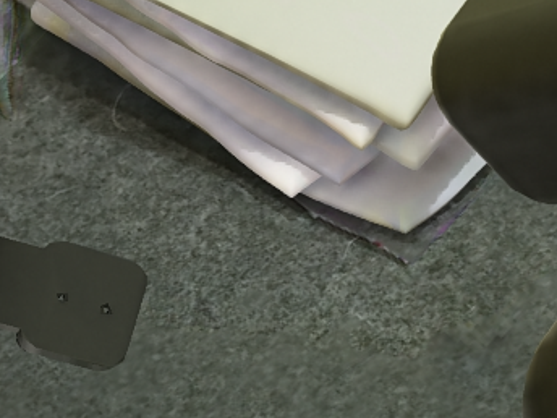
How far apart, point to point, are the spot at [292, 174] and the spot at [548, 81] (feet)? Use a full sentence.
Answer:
distance from the spot at [292, 174] to the spot at [548, 81] is roughly 2.3 ft
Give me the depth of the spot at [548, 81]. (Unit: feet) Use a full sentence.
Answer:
From the lens, the spot at [548, 81] is about 3.2 ft away.
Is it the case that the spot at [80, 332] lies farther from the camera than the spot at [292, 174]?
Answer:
No.
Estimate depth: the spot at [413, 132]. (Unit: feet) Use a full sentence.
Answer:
In this image, the depth of the spot at [413, 132] is roughly 5.4 ft.
